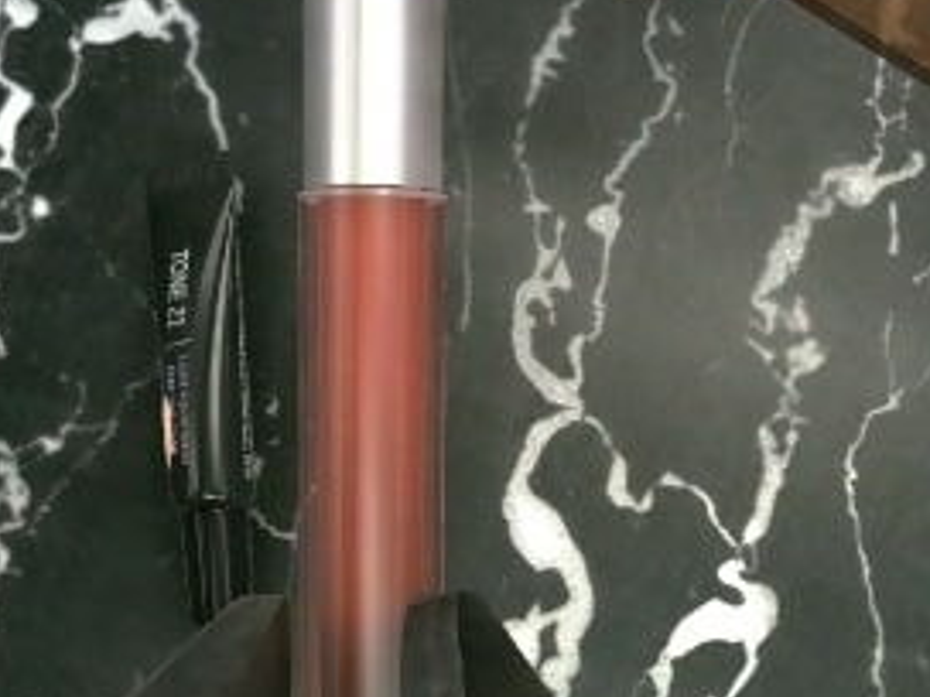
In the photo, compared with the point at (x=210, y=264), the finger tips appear lower.
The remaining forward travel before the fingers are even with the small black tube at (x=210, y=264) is 13.4 centimeters.
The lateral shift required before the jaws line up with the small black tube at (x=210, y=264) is 4.4 centimeters left.
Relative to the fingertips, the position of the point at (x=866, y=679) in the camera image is lower.
